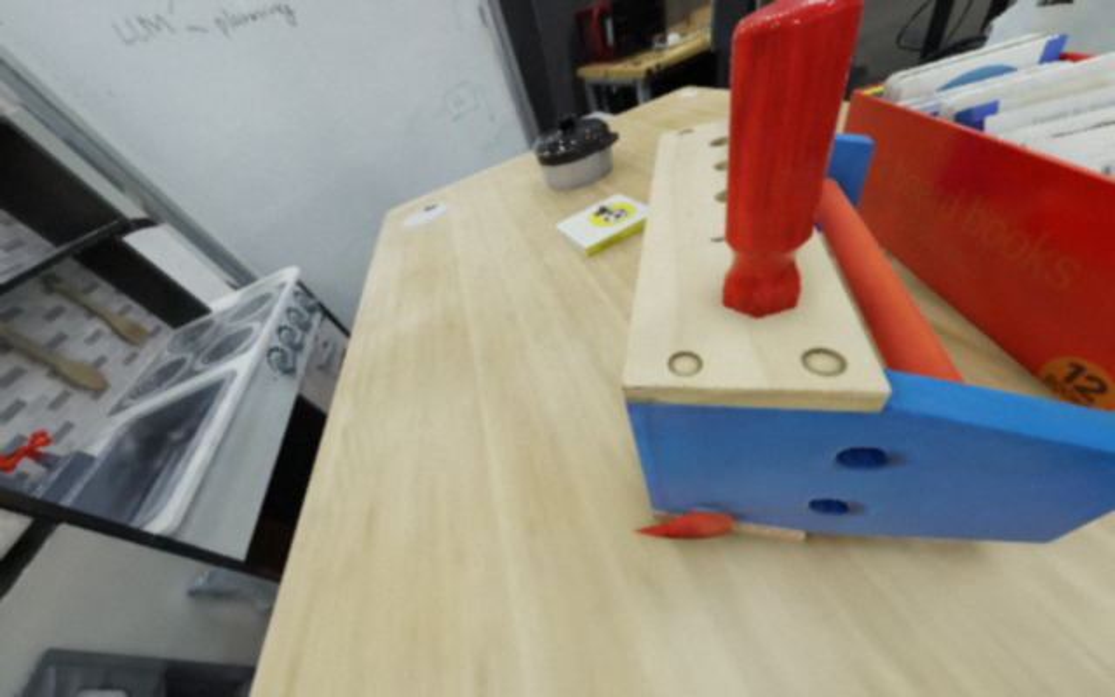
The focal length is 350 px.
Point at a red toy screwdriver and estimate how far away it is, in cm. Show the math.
Pixel: (779, 159)
Edges: (728, 142), (828, 163)
Apparent span = sqrt((828 - 728)**2 + (163 - 142)**2) = 102 px
Physical span ~ 2.4 cm
Depth = focal length * physical span / apparent span = 350 * 2.4 / 102 = 8.2 cm
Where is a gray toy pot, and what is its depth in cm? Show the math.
Pixel: (593, 155)
Edges: (543, 178), (613, 152)
Apparent span = sqrt((613 - 543)**2 + (178 - 152)**2) = 75 px
Physical span ~ 11.7 cm
Depth = focal length * physical span / apparent span = 350 * 11.7 / 75 = 54.6 cm
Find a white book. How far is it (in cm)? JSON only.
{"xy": [1020, 100], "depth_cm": 20.7}
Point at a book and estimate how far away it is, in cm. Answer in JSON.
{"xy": [962, 68], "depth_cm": 24.9}
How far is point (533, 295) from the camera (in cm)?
38.8
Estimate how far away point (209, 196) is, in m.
0.966
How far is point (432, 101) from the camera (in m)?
1.092
